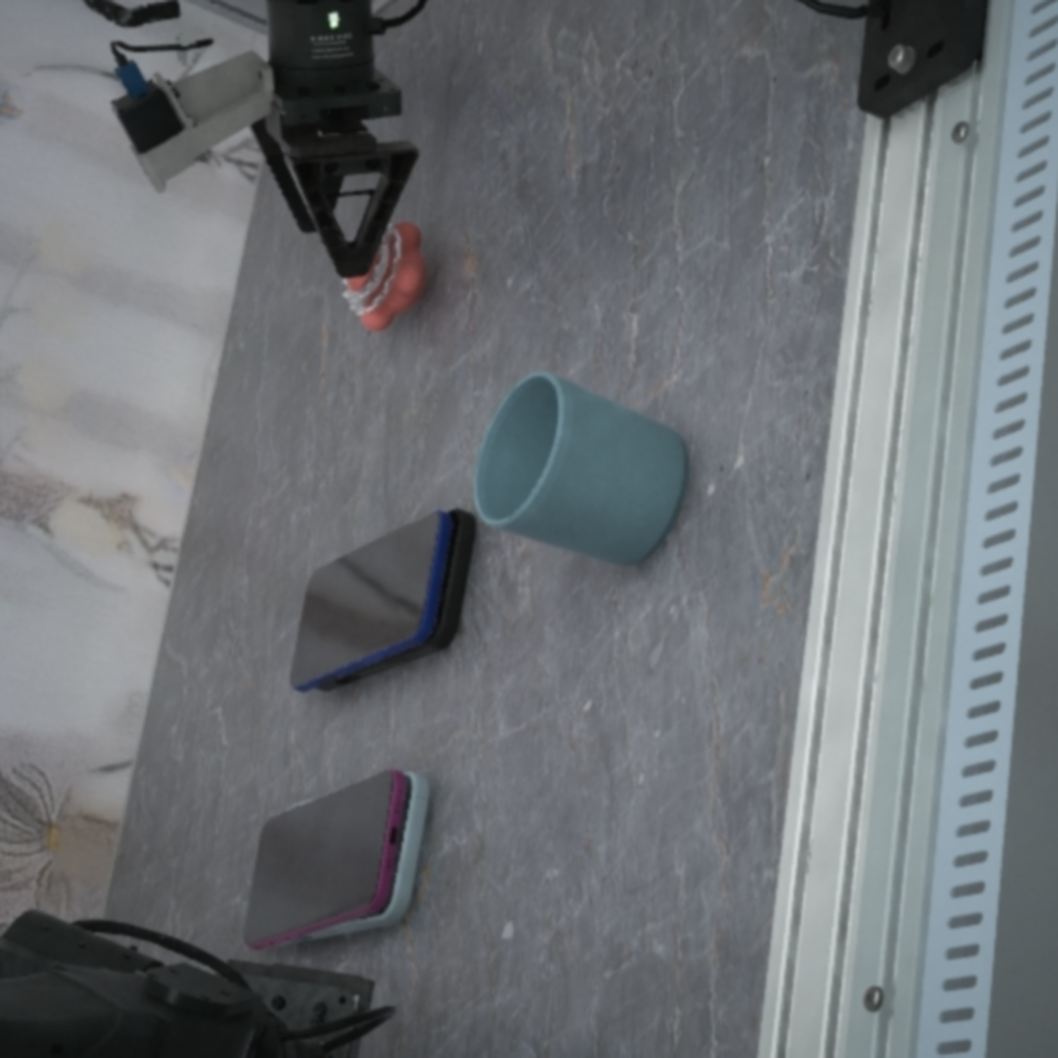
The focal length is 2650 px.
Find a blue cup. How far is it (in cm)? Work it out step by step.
Pixel: (556, 493)
Endpoints: (485, 438), (682, 503)
Apparent span = √((682 − 485)² + (503 − 438)²) = 207 px
True span ≈ 9.8 cm
Depth = focal length × true span / apparent span = 2650 × 9.8 / 207 = 125.5 cm
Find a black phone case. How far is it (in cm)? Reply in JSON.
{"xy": [464, 528], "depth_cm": 133.8}
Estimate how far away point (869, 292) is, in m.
1.109
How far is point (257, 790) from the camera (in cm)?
147.7
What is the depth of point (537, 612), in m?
1.261
